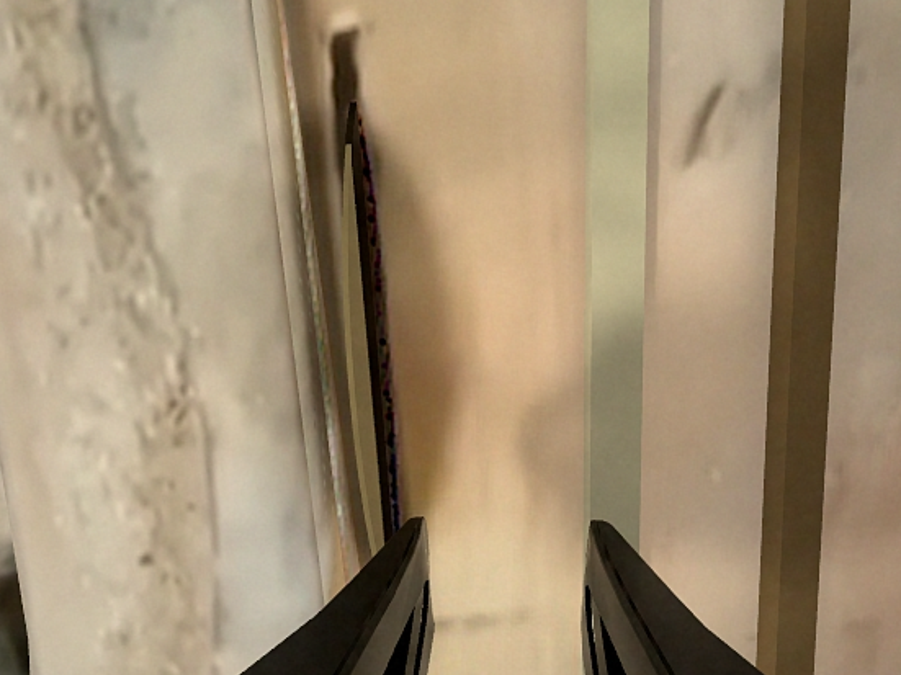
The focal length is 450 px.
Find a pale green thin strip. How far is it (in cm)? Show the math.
Location: (609, 71)
Edge pixels: (585, 278), (644, 279)
Span in pixels = √((644 - 585)² + (279 - 278)²) = 59 px
Real span ≈ 1.5 cm
Distance = focal length × real span / span in pixels = 450 × 1.5 / 59 = 11.4 cm
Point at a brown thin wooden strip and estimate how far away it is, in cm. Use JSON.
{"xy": [816, 100], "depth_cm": 11.6}
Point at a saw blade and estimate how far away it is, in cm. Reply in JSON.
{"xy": [380, 527], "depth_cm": 12.5}
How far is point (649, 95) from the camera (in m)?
0.126
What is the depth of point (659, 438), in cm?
13.5
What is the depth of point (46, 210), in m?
0.117
